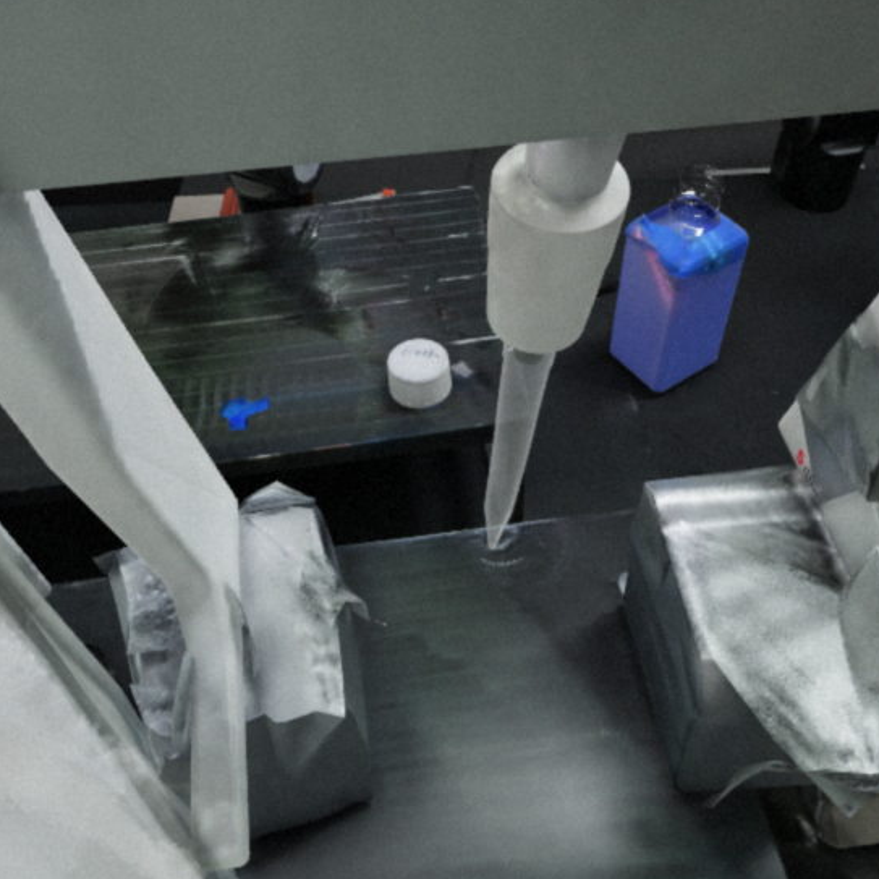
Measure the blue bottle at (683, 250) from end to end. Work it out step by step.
Physical size ≈ 18.5 cm
Endpoints: (646, 385), (707, 165)
Size in the image = √((707 - 646)² + (385 - 165)²) = 228 px
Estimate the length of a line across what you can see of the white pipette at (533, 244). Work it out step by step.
Physical size ≈ 3.5 cm
Endpoints: (487, 244), (615, 244)
Size in the image = 615 - 487 = 128 px
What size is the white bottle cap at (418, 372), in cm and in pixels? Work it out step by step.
Physical size ≈ 4.5 cm
Endpoints: (416, 338), (421, 407)
Size in the image = √((421 - 416)² + (407 - 338)²) = 69 px
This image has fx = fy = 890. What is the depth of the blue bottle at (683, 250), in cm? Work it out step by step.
Distance from the camera = focal length × physical size / size in the image = 890 × 18.5 / 228 = 72.2 cm
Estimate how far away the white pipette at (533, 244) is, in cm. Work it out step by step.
Distance from the camera = focal length × physical size / size in the image = 890 × 3.5 / 128 = 24.3 cm
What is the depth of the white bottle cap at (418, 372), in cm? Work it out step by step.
Distance from the camera = focal length × physical size / size in the image = 890 × 4.5 / 69 = 58.0 cm
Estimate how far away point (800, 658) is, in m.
0.33
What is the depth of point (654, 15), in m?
0.15
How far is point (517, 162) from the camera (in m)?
0.24
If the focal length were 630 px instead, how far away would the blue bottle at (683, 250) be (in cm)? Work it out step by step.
Distance from the camera = focal length × physical size / size in the image = 630 × 18.5 / 228 = 51.1 cm
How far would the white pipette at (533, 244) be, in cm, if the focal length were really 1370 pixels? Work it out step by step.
Distance from the camera = focal length × physical size / size in the image = 1370 × 3.5 / 128 = 37.5 cm
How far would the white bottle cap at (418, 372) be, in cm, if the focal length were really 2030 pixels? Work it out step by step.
Distance from the camera = focal length × physical size / size in the image = 2030 × 4.5 / 69 = 132.4 cm
